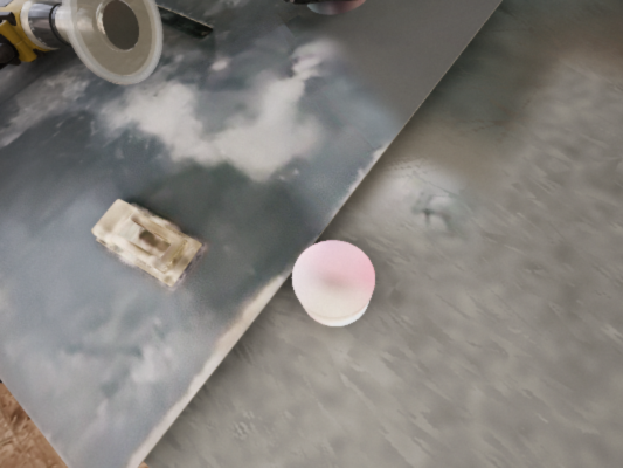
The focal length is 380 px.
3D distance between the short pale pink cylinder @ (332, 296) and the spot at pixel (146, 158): 203 mm
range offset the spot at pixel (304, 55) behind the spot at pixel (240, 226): 81 mm
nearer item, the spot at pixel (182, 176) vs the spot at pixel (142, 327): the spot at pixel (142, 327)
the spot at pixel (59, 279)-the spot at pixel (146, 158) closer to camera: the spot at pixel (59, 279)
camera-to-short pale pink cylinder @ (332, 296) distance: 239 mm
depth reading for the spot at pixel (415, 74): 330 mm
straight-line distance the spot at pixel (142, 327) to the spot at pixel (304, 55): 278 mm
